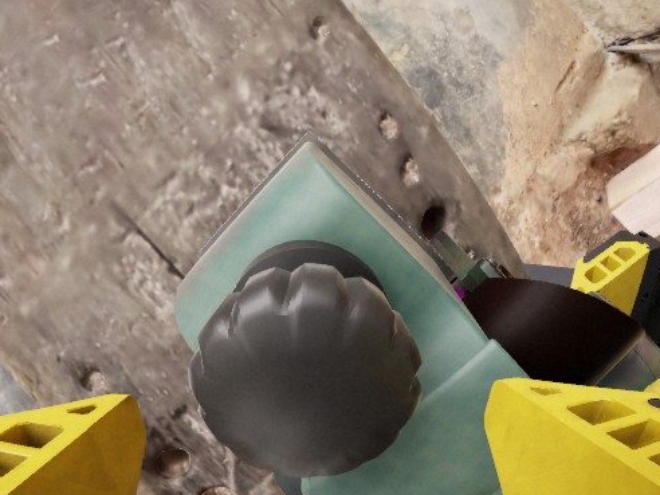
From the camera's point of view, which is nearer: point (193, 340) or point (260, 480)? Format: JSON -> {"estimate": "point (193, 340)"}
How far is point (480, 310) from me, looking through this camera? In inches, please. Format: JSON -> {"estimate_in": 5.4}
Find the depth of point (156, 200). In inches, please. Format: JSON -> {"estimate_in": 7.6}
If I'm looking through this camera, how far away is point (173, 419)? In inches, please. Format: JSON -> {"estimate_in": 7.9}
Depth to point (612, 277), please. In inches, please. Format: JSON -> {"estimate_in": 7.6}
What's the range from the camera to point (128, 2)? In inches, please. Format: JSON -> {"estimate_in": 7.1}
